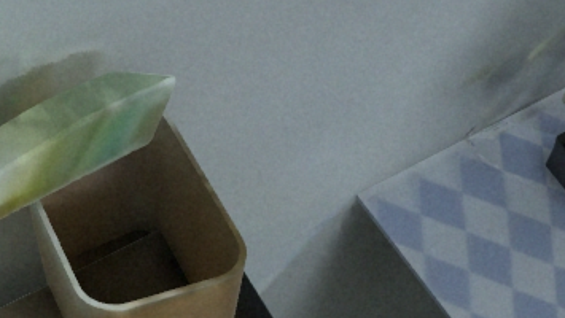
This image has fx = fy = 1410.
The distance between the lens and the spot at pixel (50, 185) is 70.7 cm.
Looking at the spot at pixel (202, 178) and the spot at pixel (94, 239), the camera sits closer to the spot at pixel (202, 178).
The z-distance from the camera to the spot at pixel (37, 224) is 75.0 cm.
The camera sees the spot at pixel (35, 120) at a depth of 68.1 cm.
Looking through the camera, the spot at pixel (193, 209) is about 76.9 cm away.
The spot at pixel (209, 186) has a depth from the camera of 72.9 cm.
